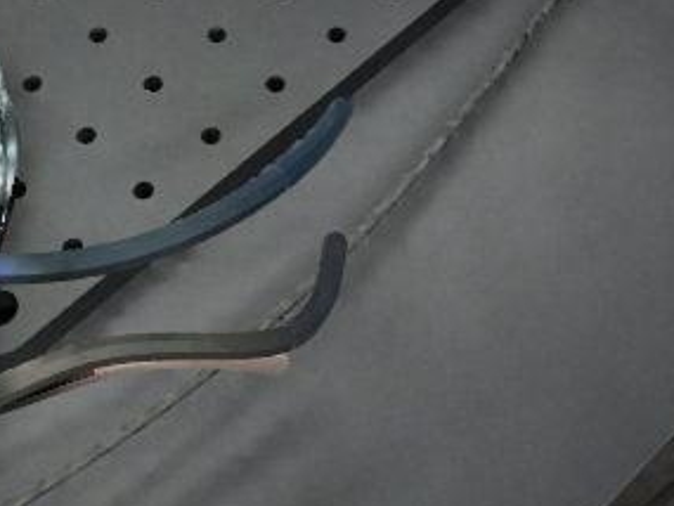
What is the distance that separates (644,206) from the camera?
0.295m

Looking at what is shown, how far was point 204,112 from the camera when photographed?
288mm

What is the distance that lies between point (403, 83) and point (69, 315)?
123 millimetres

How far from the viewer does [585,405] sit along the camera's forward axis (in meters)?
0.268

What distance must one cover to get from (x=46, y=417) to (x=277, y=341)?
3.35 inches

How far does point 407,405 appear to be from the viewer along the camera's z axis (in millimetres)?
266

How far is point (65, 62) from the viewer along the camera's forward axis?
0.294 metres

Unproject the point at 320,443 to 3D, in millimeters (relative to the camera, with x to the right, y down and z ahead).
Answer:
(-4, 49, 260)

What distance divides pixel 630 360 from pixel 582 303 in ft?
0.063

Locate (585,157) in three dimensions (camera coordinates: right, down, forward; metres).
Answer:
(0.072, -0.028, 0.301)

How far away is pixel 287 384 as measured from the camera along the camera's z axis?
267 mm

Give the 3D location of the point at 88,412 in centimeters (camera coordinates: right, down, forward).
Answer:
(-6.5, 4.2, 26.0)

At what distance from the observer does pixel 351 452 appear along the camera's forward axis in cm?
25.9

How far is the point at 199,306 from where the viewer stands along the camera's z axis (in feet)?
0.903

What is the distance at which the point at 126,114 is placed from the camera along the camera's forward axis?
287 millimetres
